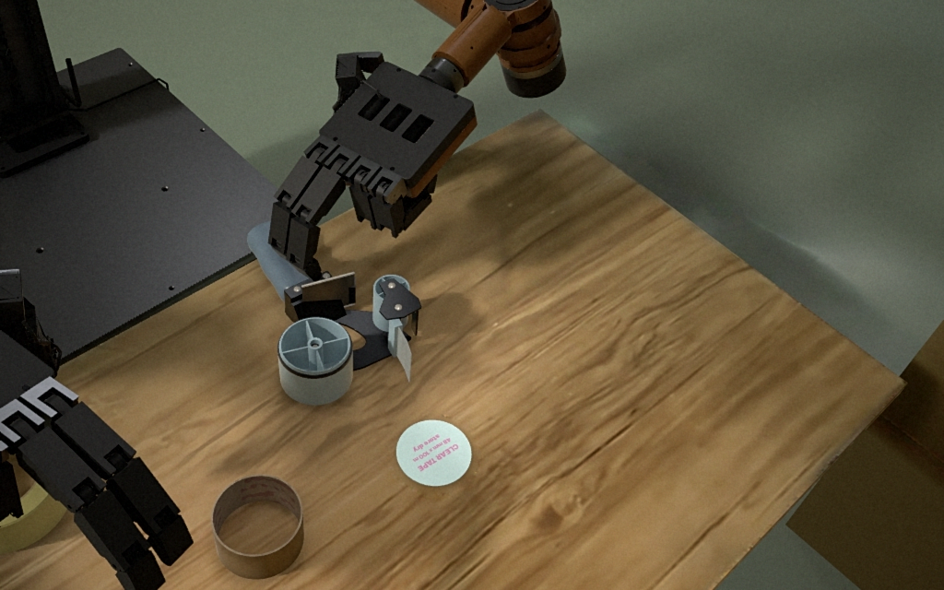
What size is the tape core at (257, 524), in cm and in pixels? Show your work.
Actual size ≈ 9.3 cm
Edge pixels: (251, 474), (264, 578)
Size in pixels = √((264 - 251)² + (578 - 474)²) = 105 px
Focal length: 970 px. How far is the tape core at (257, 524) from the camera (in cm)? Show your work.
Depth = focal length · actual size / size in pixels = 970 · 9.3 / 105 = 85.9 cm
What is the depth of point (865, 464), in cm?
161.1
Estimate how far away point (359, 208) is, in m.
1.031
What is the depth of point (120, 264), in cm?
156.7
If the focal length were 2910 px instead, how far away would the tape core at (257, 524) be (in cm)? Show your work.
Depth = focal length · actual size / size in pixels = 2910 · 9.3 / 105 = 257.7 cm
